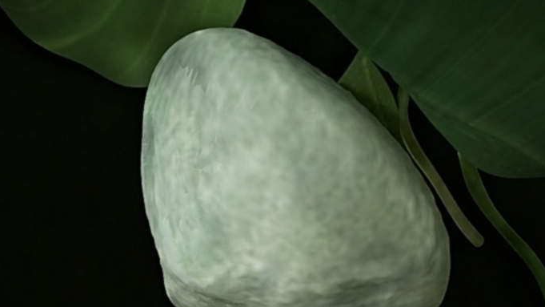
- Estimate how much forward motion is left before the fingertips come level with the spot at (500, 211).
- Ignoring sideways offset, the spot at (500, 211) is ahead of the fingertips along the tool axis by 3.1 inches.
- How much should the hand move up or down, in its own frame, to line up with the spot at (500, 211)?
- In gripper coordinates, the vertical correction needed to align with the spot at (500, 211) is 2.0 inches down.
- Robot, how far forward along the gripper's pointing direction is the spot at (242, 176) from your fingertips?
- Along where the gripper points, the separation between its tips and the spot at (242, 176) is 0.4 inches.
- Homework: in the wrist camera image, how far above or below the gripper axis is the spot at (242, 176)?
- Viewed through the wrist-mounted camera, the spot at (242, 176) is displaced vertically from the gripper's boresight by 0.7 inches up.
